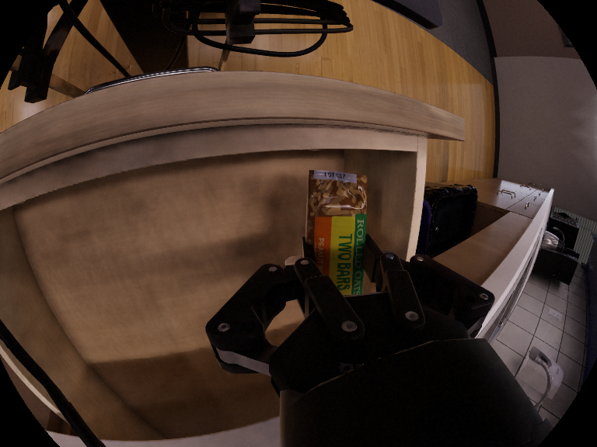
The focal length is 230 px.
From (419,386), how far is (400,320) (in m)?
0.04

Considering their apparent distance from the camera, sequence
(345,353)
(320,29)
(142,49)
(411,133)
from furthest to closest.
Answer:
(142,49) → (320,29) → (411,133) → (345,353)

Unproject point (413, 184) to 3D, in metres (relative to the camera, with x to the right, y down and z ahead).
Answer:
(0.083, -0.028, 0.147)

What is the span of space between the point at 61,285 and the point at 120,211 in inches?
4.35

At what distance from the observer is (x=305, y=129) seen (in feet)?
0.33

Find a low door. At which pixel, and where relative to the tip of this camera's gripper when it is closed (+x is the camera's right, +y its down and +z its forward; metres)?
[501,206], offset (0.895, -0.094, 0.555)

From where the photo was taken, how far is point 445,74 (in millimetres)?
1199

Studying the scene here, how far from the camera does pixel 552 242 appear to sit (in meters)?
0.85

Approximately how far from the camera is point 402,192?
0.517 feet

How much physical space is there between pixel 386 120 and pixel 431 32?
193.3 cm

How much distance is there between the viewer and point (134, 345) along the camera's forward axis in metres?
0.17

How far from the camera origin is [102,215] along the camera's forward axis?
0.445 ft

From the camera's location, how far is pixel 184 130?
0.256 feet

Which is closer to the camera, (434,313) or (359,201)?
(434,313)

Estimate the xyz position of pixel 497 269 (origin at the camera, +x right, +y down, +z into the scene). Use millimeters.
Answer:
(328, 76, 265)

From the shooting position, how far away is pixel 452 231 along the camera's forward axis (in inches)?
36.90

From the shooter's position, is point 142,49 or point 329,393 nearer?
point 329,393

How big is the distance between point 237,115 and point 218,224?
0.13 meters
